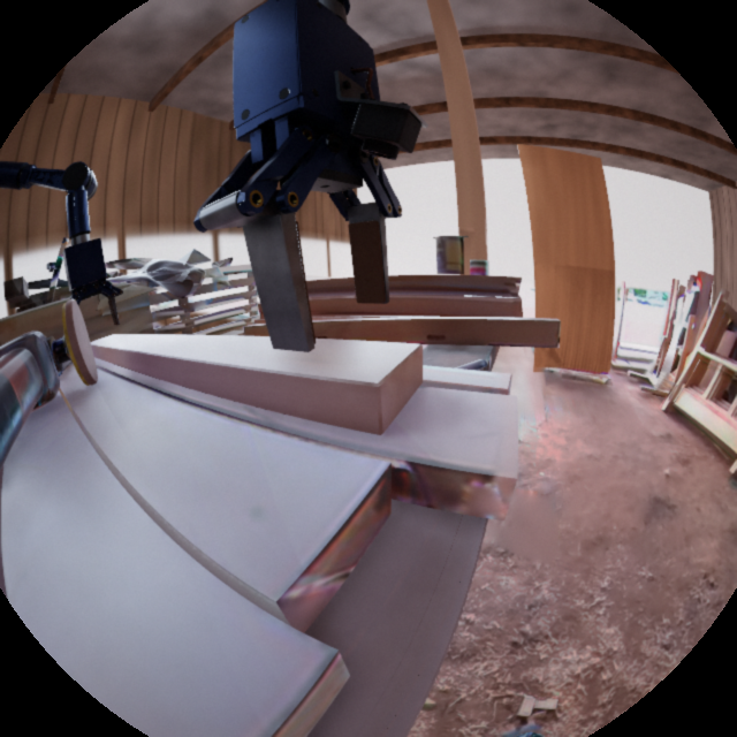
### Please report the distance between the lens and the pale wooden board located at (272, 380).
0.157 meters.

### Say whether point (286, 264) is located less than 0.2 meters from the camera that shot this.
Yes.

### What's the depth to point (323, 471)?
0.107 meters.

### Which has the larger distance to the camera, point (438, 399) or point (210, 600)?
Point (438, 399).

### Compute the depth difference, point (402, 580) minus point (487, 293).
-0.712 meters.

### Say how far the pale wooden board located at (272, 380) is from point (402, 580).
0.119 meters.

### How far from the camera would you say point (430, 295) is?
0.902 meters.

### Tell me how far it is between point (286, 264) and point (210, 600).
0.112 meters.

